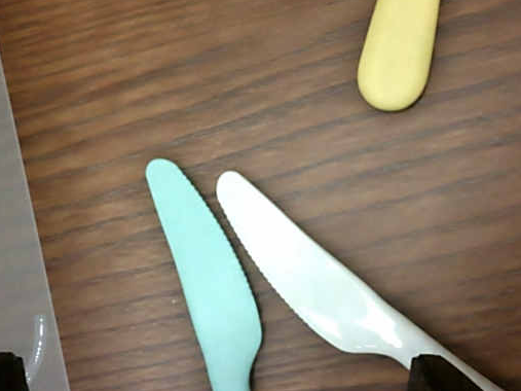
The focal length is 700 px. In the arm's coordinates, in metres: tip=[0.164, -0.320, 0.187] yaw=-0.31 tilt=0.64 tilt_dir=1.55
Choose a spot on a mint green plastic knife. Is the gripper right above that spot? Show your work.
Mint green plastic knife: pixel (230, 326)
Spot straight below the gripper: (311, 327)
Offset right in the image ≈ -0.025 m
Offset up in the image ≈ 0.000 m
Image right, in the arm's axes = (cos(yaw), sin(yaw)) = (cos(-0.31), sin(-0.31)) = (0.952, -0.305)
Image up, in the arm's axes = (-sin(yaw), cos(yaw)) = (0.305, 0.952)
Move = offset right × image right + offset up × image up = -0.025 × (0.952, -0.305) + 0.000 × (0.305, 0.952) = (-0.024, 0.008) m
Target = tip + move = (0.164, -0.320) + (-0.024, 0.008) = (0.140, -0.312) m
Length of the move = √((-0.024)² + 0.008²) = 0.025 m
Lined up (within 0.02 m)? 0.025 ≥ 0.02, so no
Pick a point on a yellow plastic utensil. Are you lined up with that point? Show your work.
Yellow plastic utensil: pixel (403, 52)
Spot straight below the gripper: (311, 327)
Offset right in the image ≈ 0.032 m
Offset up in the image ≈ 0.088 m
Image right, in the arm's axes = (cos(yaw), sin(yaw)) = (cos(-0.31), sin(-0.31)) = (0.952, -0.305)
Image up, in the arm's axes = (-sin(yaw), cos(yaw)) = (0.305, 0.952)
Move = offset right × image right + offset up × image up = 0.032 × (0.952, -0.305) + 0.088 × (0.305, 0.952) = (0.057, 0.074) m
Target = tip + move = (0.164, -0.320) + (0.057, 0.074) = (0.221, -0.246) m
Length of the move = √(0.057² + 0.074²) = 0.093 m
Lined up (within 0.02 m)? 0.093 ≥ 0.02, so no
